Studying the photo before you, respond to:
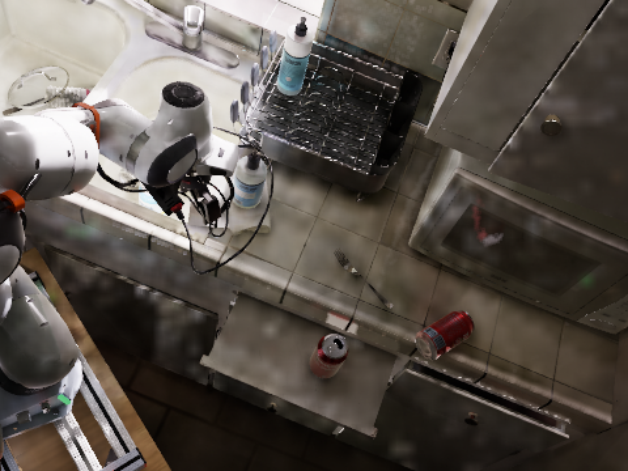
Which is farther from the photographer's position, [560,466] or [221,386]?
[221,386]

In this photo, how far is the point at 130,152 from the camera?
1.10 metres

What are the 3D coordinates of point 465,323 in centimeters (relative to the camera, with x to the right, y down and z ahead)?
(31.8, 18.6, 138.5)

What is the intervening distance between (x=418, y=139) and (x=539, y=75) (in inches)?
26.82

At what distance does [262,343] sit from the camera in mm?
1459

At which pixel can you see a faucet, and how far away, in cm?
(158, 30), 168.9 cm

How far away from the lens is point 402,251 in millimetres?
1520

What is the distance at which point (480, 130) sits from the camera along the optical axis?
1.16m

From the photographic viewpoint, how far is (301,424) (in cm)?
211.8

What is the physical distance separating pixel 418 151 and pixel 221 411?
3.581 ft

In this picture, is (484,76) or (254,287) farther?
(254,287)

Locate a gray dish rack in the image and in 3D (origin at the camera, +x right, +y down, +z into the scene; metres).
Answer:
[360, 157], at (0.113, -0.189, 1.608)

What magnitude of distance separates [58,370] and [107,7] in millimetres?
1035

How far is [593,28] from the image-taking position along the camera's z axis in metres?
0.88

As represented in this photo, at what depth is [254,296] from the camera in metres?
1.50

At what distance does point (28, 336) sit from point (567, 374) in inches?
42.80

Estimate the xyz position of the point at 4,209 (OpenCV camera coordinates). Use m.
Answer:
(-0.356, -0.029, 0.786)

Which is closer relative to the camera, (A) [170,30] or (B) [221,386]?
(A) [170,30]

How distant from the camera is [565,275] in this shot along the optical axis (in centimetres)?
136.1
